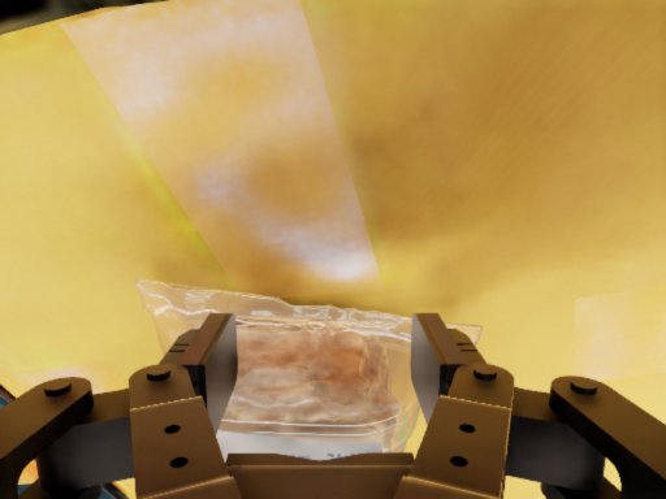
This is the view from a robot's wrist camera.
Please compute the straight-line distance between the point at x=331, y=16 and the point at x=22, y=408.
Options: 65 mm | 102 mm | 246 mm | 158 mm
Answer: 102 mm
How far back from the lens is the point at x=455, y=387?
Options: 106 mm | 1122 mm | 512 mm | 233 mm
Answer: 106 mm
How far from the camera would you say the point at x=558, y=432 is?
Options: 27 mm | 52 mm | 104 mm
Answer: 104 mm
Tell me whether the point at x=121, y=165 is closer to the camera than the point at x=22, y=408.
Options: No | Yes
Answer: No
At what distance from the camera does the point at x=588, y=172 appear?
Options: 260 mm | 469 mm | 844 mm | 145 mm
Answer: 145 mm
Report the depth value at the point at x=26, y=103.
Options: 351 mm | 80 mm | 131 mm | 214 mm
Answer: 131 mm
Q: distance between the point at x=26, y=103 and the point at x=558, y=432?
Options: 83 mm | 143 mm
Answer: 143 mm
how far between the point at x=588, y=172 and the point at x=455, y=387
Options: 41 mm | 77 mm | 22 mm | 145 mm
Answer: 77 mm
